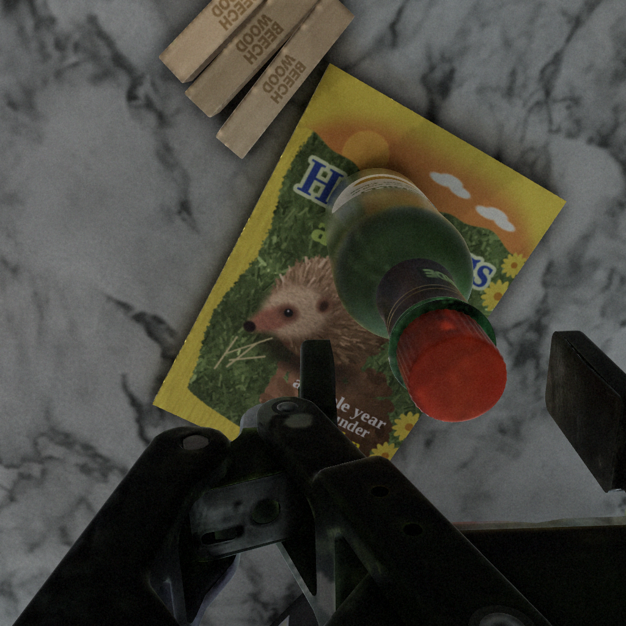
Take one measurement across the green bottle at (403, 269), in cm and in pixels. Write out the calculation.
Physical size ≈ 4.5 cm
Edges: (340, 300), (464, 240)
Apparent size = sqrt((464 - 340)^2 + (300 - 240)^2) = 138 px
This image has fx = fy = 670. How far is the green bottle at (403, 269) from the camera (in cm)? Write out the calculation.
Distance = focal length * physical size / apparent size = 670 * 4.5 / 138 = 21.8 cm
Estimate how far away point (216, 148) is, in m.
0.32
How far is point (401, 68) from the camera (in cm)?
30.6
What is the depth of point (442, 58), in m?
0.30
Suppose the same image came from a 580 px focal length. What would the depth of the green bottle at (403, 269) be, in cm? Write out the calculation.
Distance = focal length * physical size / apparent size = 580 * 4.5 / 138 = 18.9 cm
